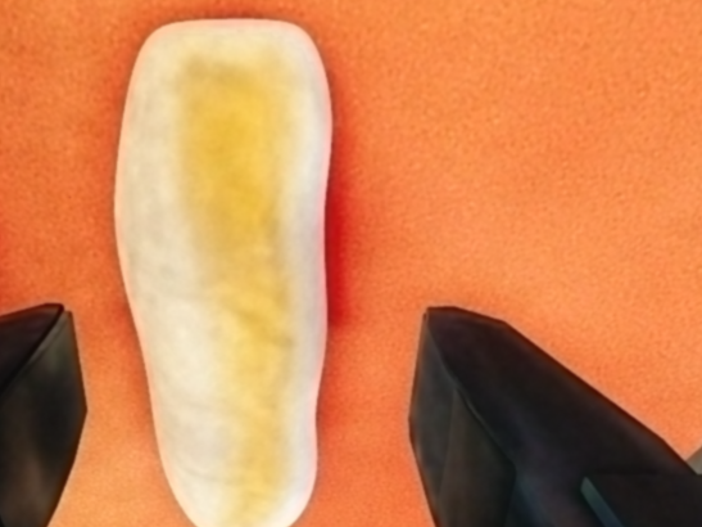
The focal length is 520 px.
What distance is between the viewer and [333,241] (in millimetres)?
97

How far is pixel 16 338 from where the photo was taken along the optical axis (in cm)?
6.2

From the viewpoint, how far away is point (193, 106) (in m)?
0.065

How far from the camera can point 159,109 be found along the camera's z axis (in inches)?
2.55

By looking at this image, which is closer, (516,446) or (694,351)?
(516,446)

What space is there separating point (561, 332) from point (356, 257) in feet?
0.150

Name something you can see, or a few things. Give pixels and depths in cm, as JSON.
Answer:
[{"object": "elongated cream-colored food", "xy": [214, 391], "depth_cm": 8.0}]

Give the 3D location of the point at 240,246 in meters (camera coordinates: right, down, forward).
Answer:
(-0.016, -0.002, 0.072)

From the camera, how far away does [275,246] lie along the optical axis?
74mm

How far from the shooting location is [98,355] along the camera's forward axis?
9.8 cm

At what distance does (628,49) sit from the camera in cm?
9.3

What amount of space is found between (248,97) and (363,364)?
62 mm

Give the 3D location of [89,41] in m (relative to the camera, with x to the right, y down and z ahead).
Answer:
(-0.043, -0.035, 0.079)

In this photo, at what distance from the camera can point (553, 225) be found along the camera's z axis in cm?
10.3

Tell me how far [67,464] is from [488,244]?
0.081 metres

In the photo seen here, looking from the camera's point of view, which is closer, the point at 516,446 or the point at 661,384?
the point at 516,446
